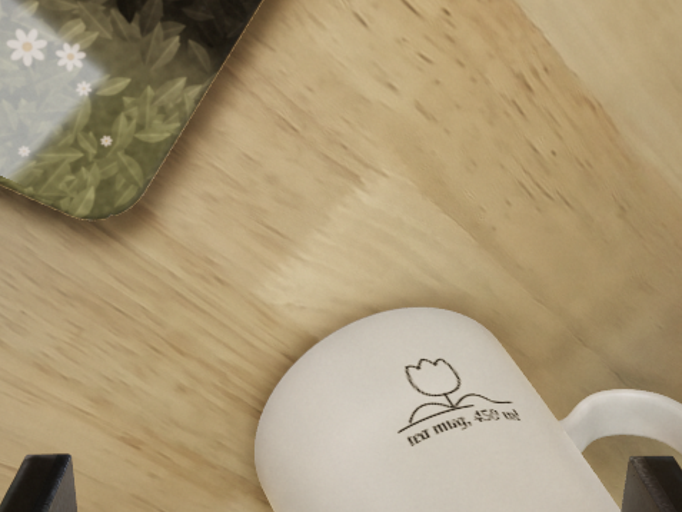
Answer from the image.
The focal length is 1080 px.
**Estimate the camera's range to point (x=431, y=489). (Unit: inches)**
10.0

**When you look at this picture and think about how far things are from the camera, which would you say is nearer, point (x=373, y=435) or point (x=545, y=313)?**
point (x=373, y=435)

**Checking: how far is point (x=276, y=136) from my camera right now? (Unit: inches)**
10.8

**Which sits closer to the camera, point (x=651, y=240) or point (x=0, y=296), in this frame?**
point (x=0, y=296)

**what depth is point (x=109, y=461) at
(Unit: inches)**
11.9

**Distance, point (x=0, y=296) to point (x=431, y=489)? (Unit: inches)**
4.6

